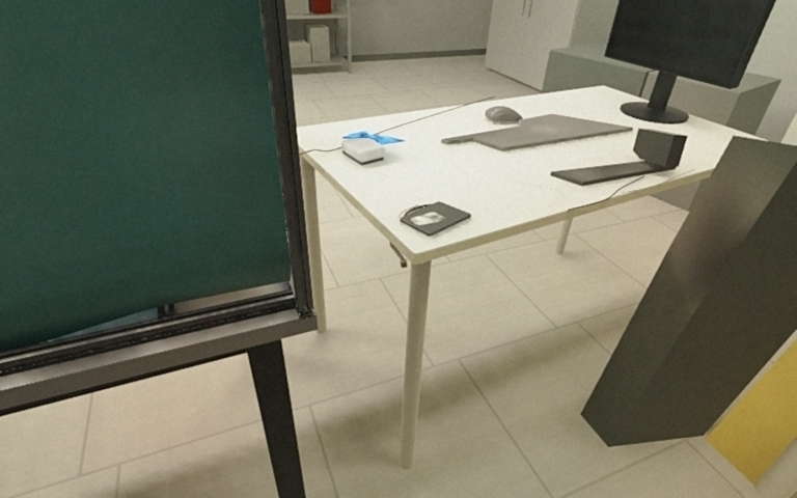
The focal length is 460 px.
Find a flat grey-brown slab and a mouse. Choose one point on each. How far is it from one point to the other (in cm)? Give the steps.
Flat grey-brown slab: at (501, 139), depth: about 118.0 cm
Mouse: at (501, 113), depth: about 130.9 cm
Difference across the image: about 10.9 cm
Depth difference = 130.9 - 118.0 = 12.9 cm
Distance = sqrt(difference across the image^2 + depth difference^2) = sqrt(10.9^2 + 12.9^2) = 16.9 cm
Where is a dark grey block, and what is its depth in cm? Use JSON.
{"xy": [659, 144], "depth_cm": 103.2}
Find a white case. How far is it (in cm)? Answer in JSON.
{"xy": [357, 145], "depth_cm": 105.6}
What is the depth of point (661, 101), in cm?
141.0
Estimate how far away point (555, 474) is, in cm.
120.5
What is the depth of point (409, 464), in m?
1.190
